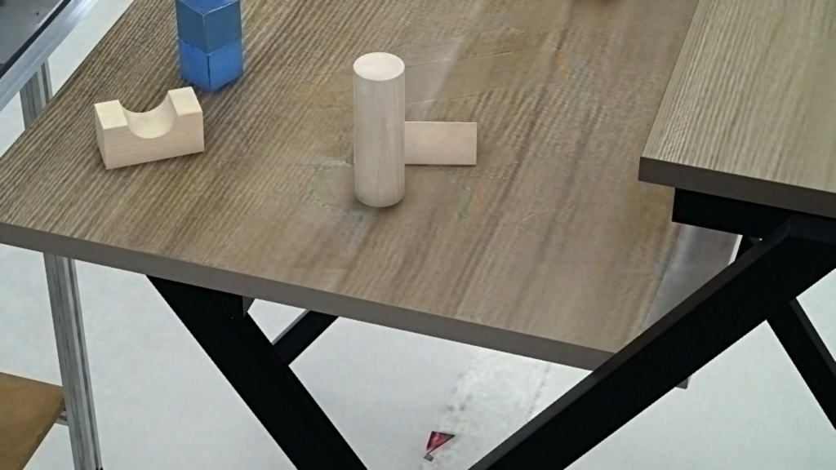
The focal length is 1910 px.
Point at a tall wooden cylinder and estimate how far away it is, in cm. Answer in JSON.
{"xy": [371, 185], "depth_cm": 111.6}
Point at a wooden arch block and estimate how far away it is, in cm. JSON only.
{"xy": [172, 117], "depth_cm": 115.4}
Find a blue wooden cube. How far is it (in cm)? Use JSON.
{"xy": [219, 69], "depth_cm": 121.6}
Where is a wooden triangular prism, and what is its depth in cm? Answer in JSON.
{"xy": [460, 150], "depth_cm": 115.7}
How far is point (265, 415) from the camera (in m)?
1.141
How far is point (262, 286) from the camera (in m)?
1.078
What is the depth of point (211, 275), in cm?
108.5
